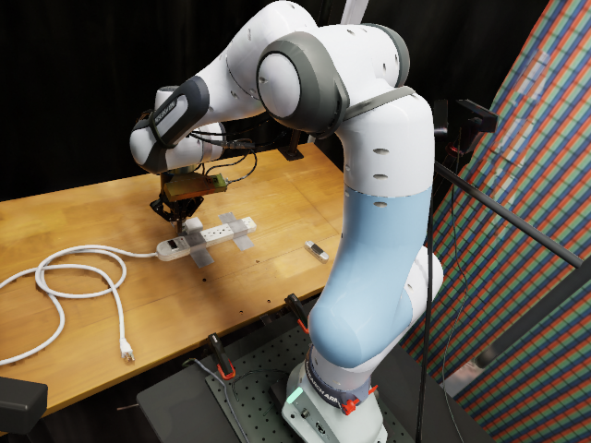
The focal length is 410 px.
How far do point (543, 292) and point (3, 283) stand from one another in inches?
54.88

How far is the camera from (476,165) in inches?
48.69

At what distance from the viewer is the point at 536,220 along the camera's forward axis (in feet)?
3.731

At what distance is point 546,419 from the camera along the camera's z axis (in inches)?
50.44

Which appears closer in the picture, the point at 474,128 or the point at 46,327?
the point at 46,327

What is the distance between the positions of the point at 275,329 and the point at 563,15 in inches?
39.61

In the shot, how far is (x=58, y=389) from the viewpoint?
793 mm

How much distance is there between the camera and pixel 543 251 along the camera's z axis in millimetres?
1145

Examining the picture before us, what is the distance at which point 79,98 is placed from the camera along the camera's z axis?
1.052m

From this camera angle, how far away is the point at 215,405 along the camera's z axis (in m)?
0.823

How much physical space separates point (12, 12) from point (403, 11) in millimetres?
972

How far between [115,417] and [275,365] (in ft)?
2.949

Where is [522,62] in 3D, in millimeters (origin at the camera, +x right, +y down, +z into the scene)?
(587, -412, 1055)

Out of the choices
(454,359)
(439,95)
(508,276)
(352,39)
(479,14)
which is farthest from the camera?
(454,359)

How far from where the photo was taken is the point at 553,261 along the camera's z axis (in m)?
1.130

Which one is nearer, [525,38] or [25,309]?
[25,309]

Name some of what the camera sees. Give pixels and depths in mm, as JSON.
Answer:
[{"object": "white power strip", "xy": [162, 253], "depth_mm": 1047}]

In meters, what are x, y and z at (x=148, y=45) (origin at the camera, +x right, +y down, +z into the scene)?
(-0.382, -0.456, 1.057)
